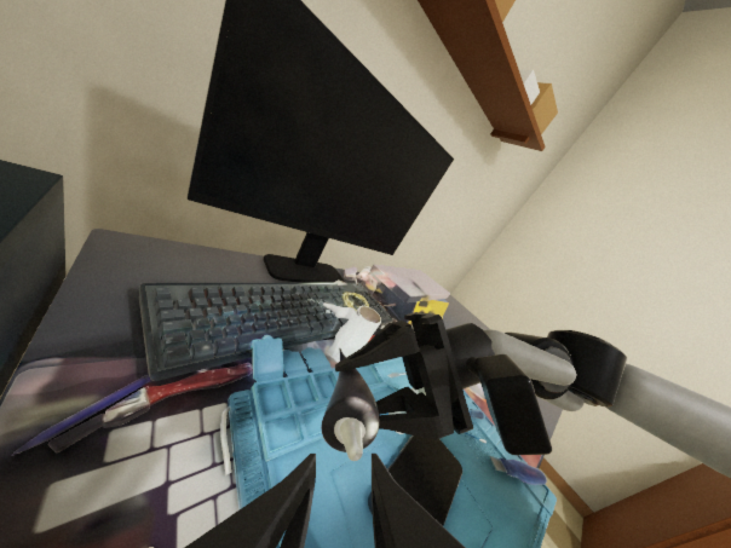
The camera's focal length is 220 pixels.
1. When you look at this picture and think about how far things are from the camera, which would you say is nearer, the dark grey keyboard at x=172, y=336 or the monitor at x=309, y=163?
The dark grey keyboard
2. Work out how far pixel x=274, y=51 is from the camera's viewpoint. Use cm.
32.4 cm
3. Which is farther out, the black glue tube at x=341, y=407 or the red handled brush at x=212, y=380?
The red handled brush
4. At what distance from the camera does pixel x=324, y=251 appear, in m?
1.047 m
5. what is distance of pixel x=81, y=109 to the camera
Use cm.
47.1 cm
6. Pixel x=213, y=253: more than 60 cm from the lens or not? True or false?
False
